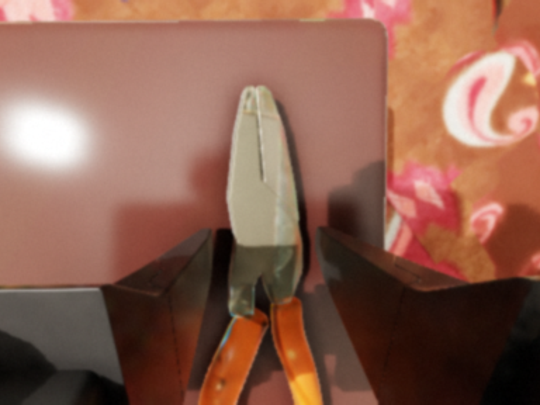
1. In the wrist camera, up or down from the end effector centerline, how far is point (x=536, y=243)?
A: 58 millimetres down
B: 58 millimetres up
A
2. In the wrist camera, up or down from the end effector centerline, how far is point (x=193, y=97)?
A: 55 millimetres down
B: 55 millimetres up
B
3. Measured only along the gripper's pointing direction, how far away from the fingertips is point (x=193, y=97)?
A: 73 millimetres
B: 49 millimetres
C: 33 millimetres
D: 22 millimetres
D
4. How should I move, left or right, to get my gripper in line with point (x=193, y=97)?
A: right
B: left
B
